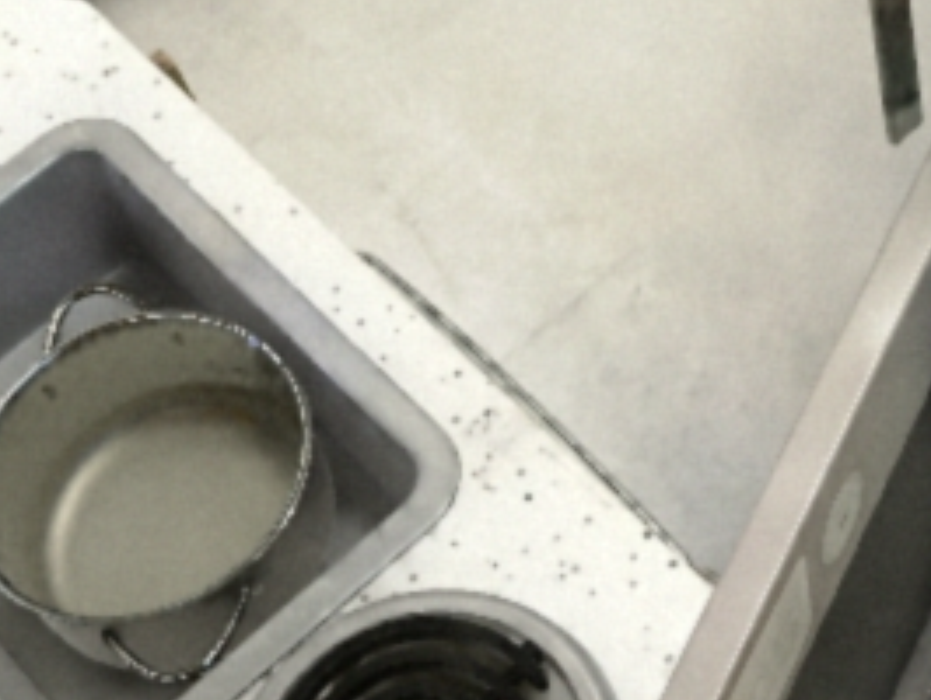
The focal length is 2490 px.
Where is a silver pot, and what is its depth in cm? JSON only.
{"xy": [197, 526], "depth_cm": 95.6}
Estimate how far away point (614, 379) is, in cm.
155.8
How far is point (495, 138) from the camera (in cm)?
167.5
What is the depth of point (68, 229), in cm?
100.1
